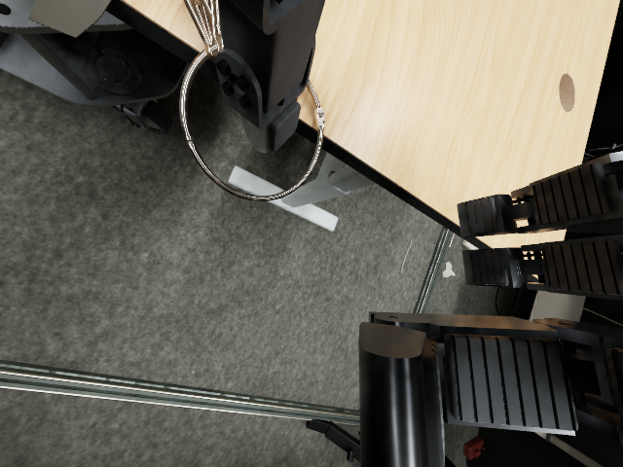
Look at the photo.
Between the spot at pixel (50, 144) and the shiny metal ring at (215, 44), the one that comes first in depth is the shiny metal ring at (215, 44).
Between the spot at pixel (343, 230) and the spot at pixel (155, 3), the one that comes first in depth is the spot at pixel (155, 3).
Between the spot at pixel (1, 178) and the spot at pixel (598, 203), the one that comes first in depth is the spot at pixel (598, 203).
